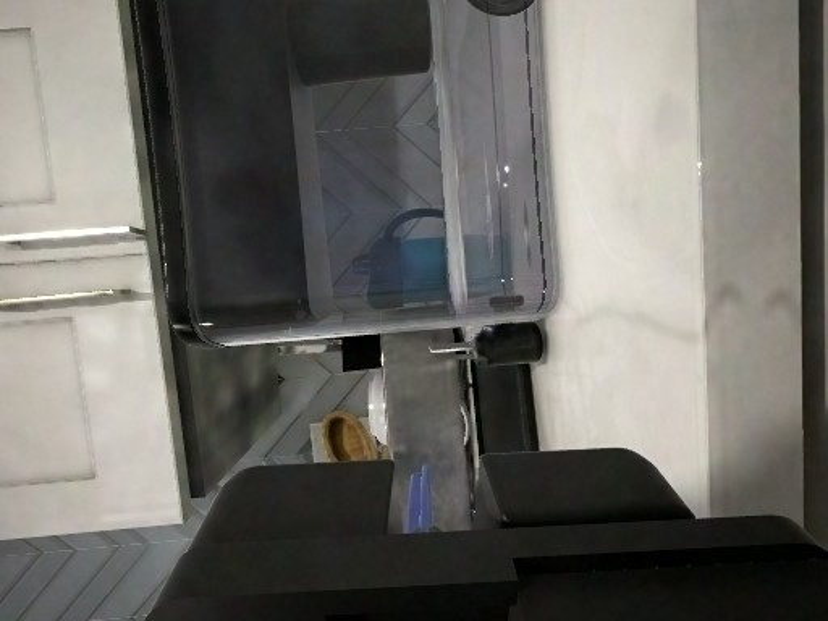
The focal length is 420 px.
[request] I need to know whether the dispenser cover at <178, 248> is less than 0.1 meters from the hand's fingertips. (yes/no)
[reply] no
